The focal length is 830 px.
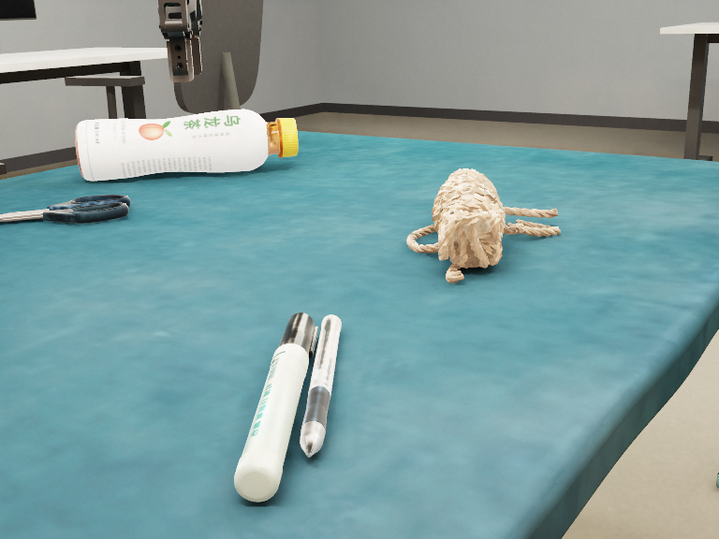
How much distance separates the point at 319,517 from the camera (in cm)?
27.5

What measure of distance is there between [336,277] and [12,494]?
25.9 centimetres

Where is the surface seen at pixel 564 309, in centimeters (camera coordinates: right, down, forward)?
(11.1, 2.2, 45.2)

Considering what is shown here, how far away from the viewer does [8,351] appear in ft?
1.376

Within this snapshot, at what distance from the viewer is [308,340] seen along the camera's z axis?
391 mm

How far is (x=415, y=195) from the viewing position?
0.734 m

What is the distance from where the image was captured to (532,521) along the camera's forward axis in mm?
274

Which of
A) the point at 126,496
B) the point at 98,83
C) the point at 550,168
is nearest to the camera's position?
the point at 126,496

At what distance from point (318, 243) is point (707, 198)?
13.03 inches

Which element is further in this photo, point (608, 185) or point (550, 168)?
point (550, 168)

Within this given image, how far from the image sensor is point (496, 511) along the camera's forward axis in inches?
10.80

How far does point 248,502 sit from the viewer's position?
28.4cm

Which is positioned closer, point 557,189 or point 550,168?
point 557,189

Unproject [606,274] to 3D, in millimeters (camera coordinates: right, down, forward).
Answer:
(150, 3, 506)

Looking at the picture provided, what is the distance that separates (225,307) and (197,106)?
231.2 cm

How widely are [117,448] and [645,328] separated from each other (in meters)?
0.261

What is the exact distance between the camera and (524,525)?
0.271 meters

